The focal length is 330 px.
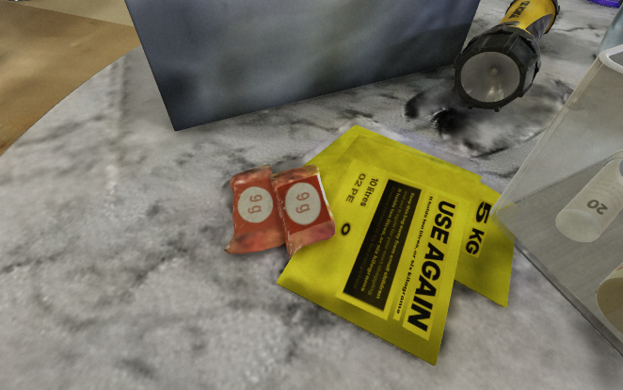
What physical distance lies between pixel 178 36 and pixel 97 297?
182 millimetres

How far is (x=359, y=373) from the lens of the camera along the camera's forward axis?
17.8 cm

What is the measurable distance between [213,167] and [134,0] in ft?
0.41

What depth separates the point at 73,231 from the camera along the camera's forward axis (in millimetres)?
228

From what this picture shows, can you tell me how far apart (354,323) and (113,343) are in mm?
135

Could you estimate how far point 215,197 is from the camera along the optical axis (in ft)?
0.81

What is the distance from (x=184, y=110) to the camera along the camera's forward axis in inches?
10.97

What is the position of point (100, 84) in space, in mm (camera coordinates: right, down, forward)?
(-220, -115, 335)

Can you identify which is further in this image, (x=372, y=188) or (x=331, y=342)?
(x=372, y=188)

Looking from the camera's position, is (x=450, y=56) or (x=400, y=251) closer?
(x=400, y=251)

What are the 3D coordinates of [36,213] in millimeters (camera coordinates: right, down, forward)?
(-200, 13, 237)

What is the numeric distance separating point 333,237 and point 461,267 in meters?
0.08

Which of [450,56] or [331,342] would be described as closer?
[331,342]

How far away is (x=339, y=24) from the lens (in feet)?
0.89

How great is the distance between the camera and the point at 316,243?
0.22m

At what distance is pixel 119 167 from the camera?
0.27 metres

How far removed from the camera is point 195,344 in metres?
0.19
